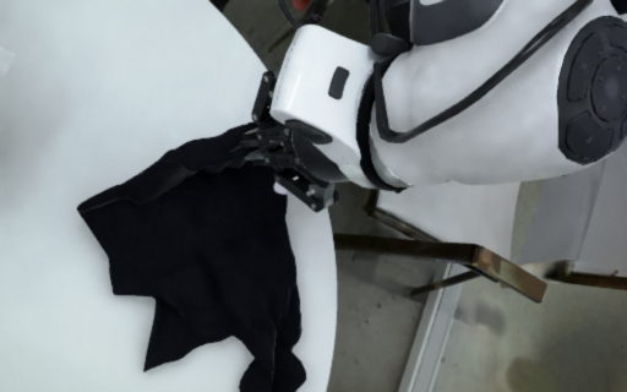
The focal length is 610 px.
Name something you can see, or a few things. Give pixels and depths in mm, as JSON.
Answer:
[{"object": "black shirt", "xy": [169, 226], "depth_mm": 651}]

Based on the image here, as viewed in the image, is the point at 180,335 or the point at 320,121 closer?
the point at 320,121

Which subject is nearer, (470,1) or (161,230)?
(470,1)

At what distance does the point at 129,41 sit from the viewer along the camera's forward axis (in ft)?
2.283

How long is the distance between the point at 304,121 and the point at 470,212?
1.002 m

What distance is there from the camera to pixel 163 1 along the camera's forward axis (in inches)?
28.29

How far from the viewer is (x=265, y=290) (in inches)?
28.04

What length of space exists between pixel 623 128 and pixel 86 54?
1.834 ft

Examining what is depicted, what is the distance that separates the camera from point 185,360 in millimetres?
696

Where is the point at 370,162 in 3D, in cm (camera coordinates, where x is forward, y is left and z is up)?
(38.4, -3.6, 2.1)

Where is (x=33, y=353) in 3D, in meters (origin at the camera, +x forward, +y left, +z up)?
(0.624, 0.285, -0.160)

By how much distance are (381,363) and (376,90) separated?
4.541 feet

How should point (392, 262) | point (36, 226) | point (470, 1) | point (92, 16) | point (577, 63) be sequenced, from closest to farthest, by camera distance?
point (577, 63)
point (470, 1)
point (36, 226)
point (92, 16)
point (392, 262)

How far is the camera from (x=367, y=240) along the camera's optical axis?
1302 millimetres

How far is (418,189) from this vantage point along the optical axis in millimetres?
1246

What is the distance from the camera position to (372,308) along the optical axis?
1645 millimetres

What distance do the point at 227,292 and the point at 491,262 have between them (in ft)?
1.893

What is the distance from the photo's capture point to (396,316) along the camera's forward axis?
167.8 cm
